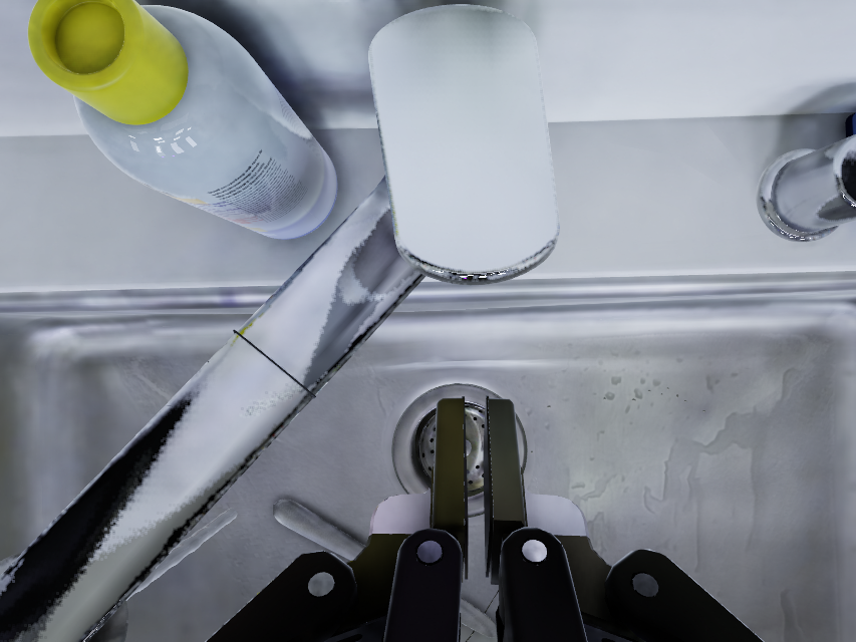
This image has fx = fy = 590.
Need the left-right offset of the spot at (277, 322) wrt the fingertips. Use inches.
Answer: left: 3.0 inches
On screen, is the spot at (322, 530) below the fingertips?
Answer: yes
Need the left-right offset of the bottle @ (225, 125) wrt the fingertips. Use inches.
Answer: left: 3.2 inches
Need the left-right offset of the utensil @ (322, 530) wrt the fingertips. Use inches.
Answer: left: 4.5 inches
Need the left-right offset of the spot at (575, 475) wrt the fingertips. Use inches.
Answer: right: 4.0 inches
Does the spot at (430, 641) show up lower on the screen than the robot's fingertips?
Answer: yes
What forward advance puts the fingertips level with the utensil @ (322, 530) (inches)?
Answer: about 7.9 inches
